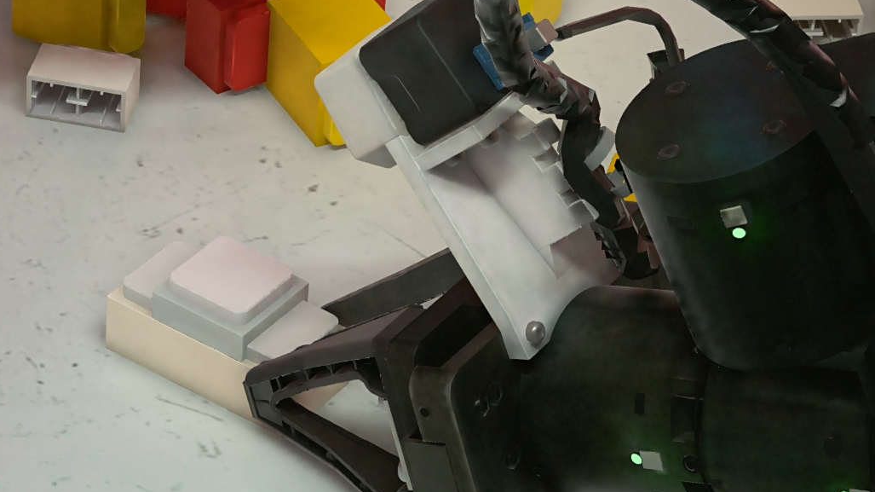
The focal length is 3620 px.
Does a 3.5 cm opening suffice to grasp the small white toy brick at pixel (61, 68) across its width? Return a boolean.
true
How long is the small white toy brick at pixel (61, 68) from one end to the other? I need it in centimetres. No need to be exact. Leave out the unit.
4
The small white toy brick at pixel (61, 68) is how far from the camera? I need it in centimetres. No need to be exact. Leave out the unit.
113
